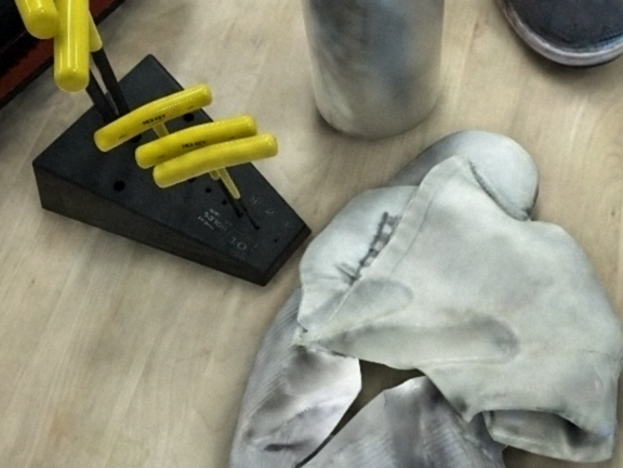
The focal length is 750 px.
The small yellow wrench at 153,109 has a depth from the camera of 46 centimeters.
The range from the camera to the point at 399,212 is 51 centimeters.
The large yellow wrench at 68,39 sits 42 centimeters from the camera.
From the lens, the off-white crumpled cloth at 424,271 is about 50 centimeters away.
As for the point at 104,452 and the point at 515,134, the farther away is the point at 515,134.
When the point at 267,1 and the point at 227,211 are compared by distance to the camera, the closer is the point at 227,211.
